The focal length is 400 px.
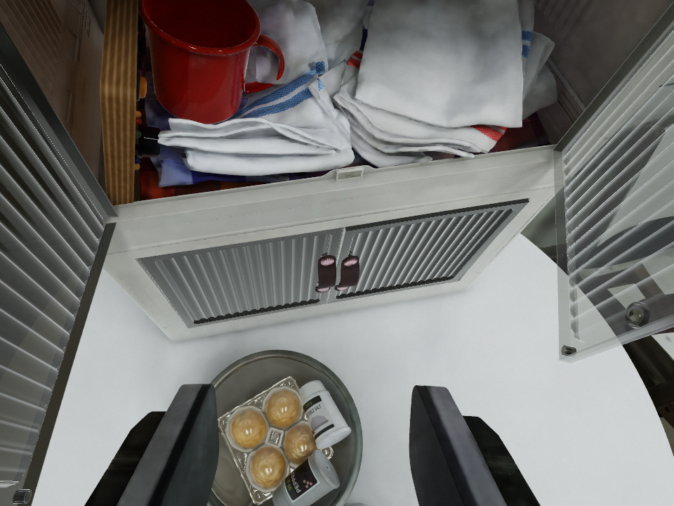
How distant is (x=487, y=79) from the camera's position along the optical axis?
0.348 m

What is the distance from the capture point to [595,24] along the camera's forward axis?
35.7 centimetres

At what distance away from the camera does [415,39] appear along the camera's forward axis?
14.40 inches

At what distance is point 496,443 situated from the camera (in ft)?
0.240

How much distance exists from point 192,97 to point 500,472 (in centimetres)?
33.3

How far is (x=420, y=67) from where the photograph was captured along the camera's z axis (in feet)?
1.165

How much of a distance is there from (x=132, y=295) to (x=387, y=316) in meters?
0.363

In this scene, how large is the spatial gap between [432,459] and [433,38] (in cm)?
38.3

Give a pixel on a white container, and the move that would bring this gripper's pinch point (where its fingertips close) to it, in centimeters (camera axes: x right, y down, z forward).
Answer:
[326, 421], offset (-0.6, 15.4, 36.2)

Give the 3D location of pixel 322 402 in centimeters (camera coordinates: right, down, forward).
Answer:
(-1.8, 17.5, 46.6)

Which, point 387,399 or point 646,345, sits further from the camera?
point 646,345

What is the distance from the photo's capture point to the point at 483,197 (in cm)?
39.8

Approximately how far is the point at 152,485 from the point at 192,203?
27.9 cm

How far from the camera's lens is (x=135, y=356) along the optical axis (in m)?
0.550

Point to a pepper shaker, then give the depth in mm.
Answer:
(298,487), 426 mm

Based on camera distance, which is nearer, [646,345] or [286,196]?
[286,196]

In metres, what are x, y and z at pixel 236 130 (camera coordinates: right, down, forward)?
(-0.080, -0.097, 0.309)

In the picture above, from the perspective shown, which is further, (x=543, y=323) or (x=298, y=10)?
(x=543, y=323)

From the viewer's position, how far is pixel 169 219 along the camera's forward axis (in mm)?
310
